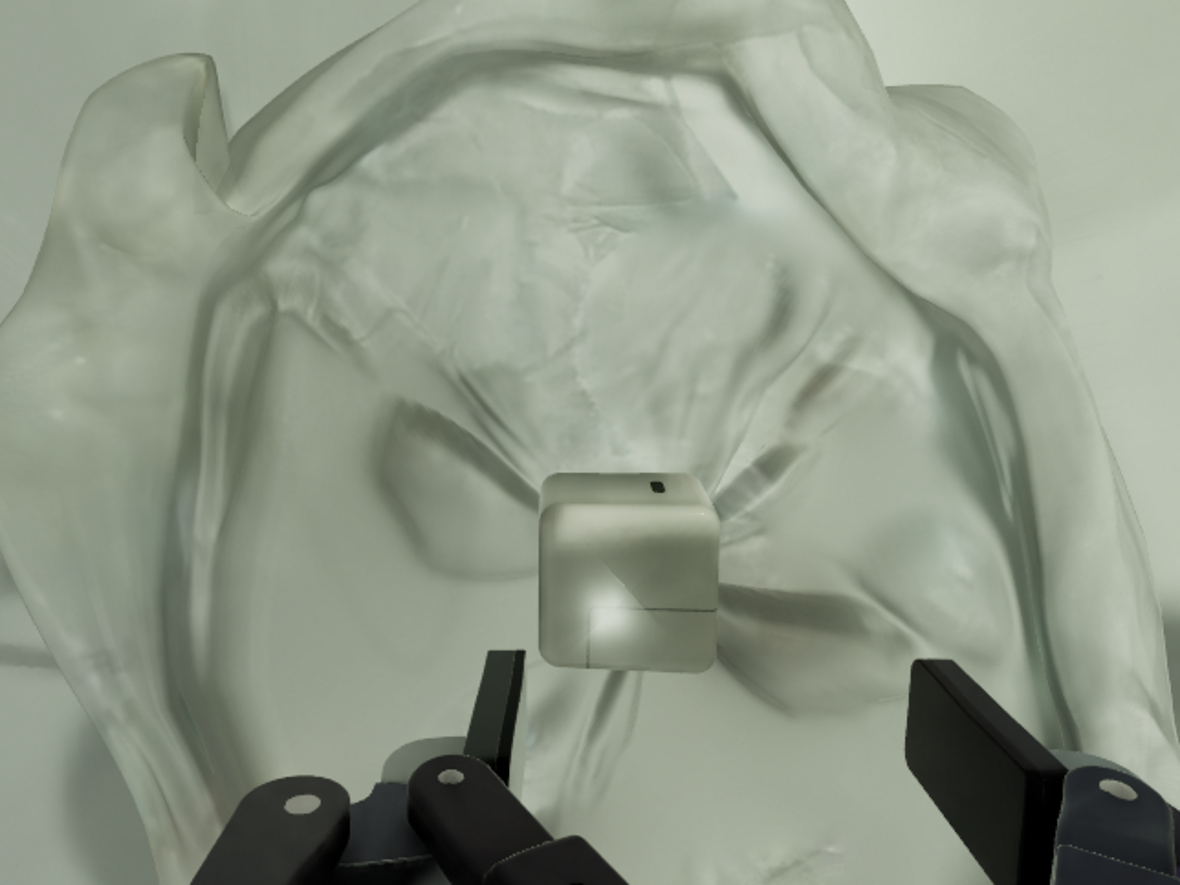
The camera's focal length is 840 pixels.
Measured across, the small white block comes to 4.3 centimeters.
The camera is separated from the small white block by 19.9 centimeters.
